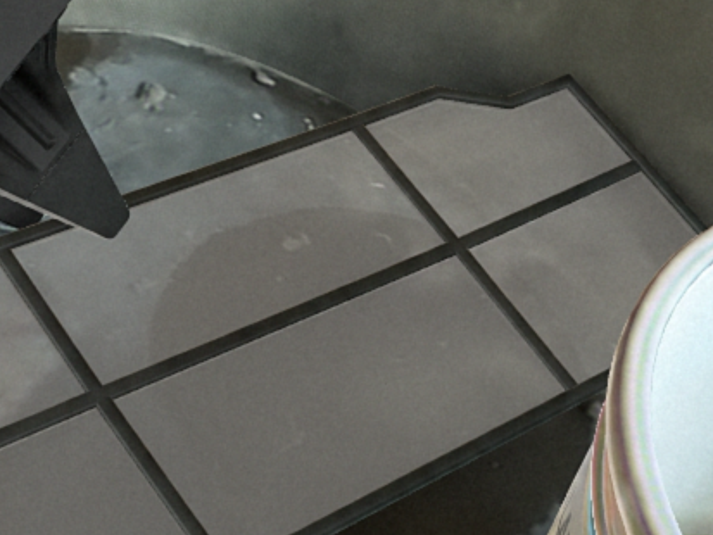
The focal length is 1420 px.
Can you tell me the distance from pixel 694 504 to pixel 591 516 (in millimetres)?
131

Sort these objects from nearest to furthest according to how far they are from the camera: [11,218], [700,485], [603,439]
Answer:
[603,439]
[700,485]
[11,218]

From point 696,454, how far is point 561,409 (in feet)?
0.282

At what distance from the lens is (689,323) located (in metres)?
0.328

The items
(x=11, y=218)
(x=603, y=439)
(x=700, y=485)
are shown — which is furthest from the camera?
(x=11, y=218)

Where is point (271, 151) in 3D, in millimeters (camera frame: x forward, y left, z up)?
(506, 30, 41)

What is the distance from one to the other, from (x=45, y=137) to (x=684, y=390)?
189 millimetres

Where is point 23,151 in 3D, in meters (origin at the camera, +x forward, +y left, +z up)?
(0.396, 0.094, 0.033)

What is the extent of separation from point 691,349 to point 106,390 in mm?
177

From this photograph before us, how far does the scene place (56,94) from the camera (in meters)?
0.397

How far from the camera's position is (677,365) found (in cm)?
34.4

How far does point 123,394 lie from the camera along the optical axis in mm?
425

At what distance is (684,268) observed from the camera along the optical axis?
305mm

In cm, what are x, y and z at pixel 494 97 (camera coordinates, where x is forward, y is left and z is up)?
(55.8, -5.4, 6.6)

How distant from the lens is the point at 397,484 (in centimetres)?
43.3

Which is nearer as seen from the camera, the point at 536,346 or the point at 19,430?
the point at 19,430

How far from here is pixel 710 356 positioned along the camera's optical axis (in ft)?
1.159

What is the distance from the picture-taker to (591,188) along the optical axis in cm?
54.5

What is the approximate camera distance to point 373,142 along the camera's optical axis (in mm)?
525

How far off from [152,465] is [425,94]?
8.00 inches

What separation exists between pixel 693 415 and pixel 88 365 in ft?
0.586
